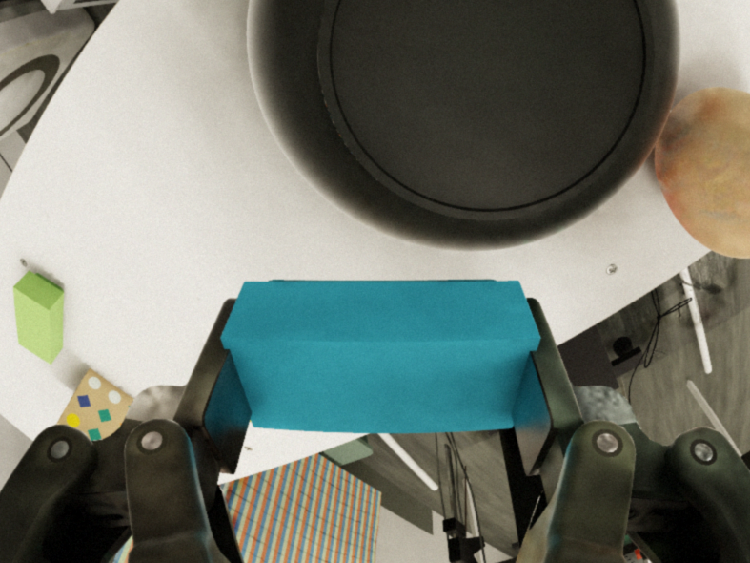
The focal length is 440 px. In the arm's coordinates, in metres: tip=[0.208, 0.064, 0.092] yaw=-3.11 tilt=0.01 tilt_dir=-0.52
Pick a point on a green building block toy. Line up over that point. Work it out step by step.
Green building block toy: pixel (34, 323)
Going straight down, the gripper lands at: (385, 231)
Offset right in the picture ≈ -0.237 m
Offset up in the picture ≈ -0.091 m
Picture right, in the arm's axes = (cos(yaw), sin(yaw)) = (cos(-3.11), sin(-3.11)) = (-1.000, -0.032)
Picture up, in the arm's axes = (-sin(yaw), cos(yaw)) = (0.032, -1.000)
Move = offset right × picture right + offset up × picture up = -0.237 × (-1.000, -0.032) + (-0.091) × (0.032, -1.000) = (0.234, 0.099) m
Target = tip + move = (0.208, 0.064) + (0.234, 0.099) = (0.442, 0.163) m
Length of the move = √(0.234² + 0.099²) = 0.254 m
Lined up before moving (within 0.02 m)? 0.254 ≥ 0.02, so no
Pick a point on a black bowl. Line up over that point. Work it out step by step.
Black bowl: pixel (491, 2)
Going straight down, the gripper lands at: (385, 231)
Offset right in the picture ≈ 0.027 m
Offset up in the picture ≈ 0.075 m
Picture right, in the arm's axes = (cos(yaw), sin(yaw)) = (cos(-3.11), sin(-3.11)) = (-1.000, -0.032)
Picture up, in the arm's axes = (-sin(yaw), cos(yaw)) = (0.032, -1.000)
Move = offset right × picture right + offset up × picture up = 0.027 × (-1.000, -0.032) + 0.075 × (0.032, -1.000) = (-0.025, -0.076) m
Target = tip + move = (0.208, 0.064) + (-0.025, -0.076) = (0.183, -0.012) m
Length of the move = √((-0.025)² + (-0.076)²) = 0.080 m
Lined up before moving (within 0.02 m)? 0.080 ≥ 0.02, so no
